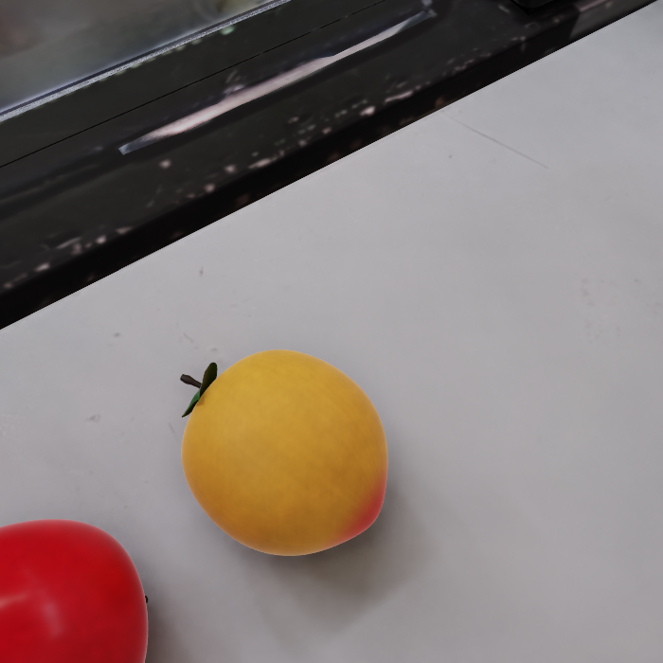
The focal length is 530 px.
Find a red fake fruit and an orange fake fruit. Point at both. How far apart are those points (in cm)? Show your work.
Red fake fruit: at (42, 592), depth: about 15.5 cm
Orange fake fruit: at (292, 494), depth: about 16.9 cm
Offset across the image: about 7.7 cm
Depth offset = 16.9 - 15.5 = 1.4 cm
Total distance = sqrt(offset across the image^2 + depth offset^2) = sqrt(7.7^2 + 1.4^2) = 7.8 cm
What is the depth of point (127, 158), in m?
0.312
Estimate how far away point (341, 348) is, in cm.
26.4
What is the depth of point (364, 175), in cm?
30.9
